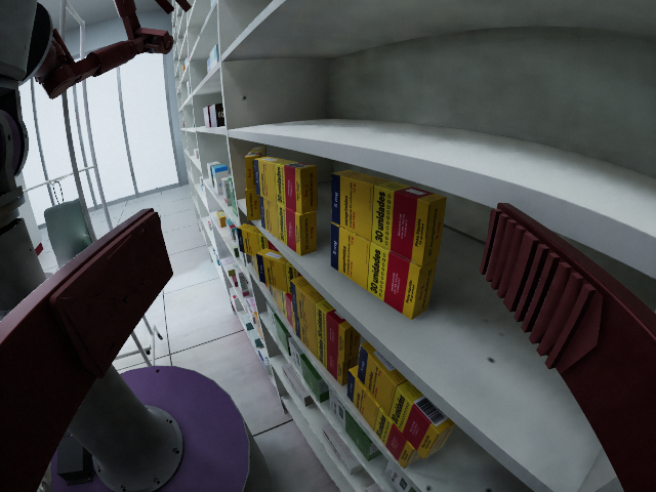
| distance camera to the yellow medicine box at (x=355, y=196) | 10.5 inches |
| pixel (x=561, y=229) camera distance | 3.4 inches |
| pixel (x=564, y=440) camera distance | 4.7 inches |
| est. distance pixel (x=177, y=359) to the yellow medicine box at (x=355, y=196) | 48.9 inches |
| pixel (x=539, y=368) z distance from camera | 6.9 inches |
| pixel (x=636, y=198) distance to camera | 3.4 inches |
